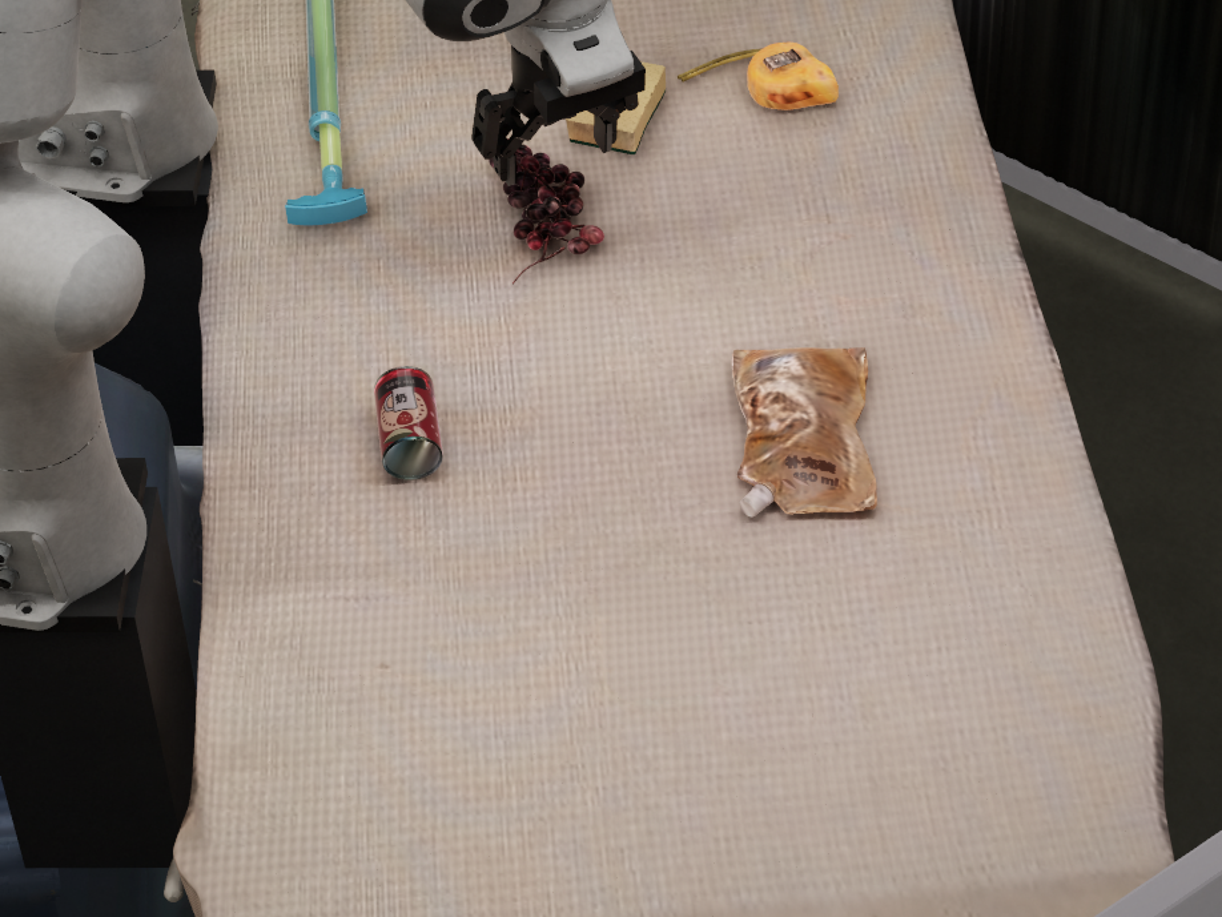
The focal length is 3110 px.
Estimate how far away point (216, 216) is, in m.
2.803
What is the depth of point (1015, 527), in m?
2.514
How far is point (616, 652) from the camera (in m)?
2.425
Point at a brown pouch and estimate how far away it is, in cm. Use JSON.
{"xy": [783, 451], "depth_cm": 254.7}
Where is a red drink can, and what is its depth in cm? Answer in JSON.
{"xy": [398, 417], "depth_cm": 254.3}
